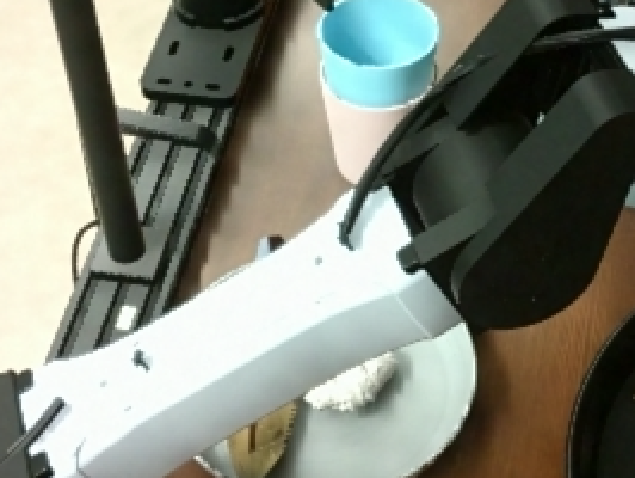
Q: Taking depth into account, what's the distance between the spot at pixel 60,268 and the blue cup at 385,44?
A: 41.9 in
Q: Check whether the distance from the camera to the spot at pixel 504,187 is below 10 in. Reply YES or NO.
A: NO
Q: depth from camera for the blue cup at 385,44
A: 39.9 in
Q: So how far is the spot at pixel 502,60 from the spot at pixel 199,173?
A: 16.6 in
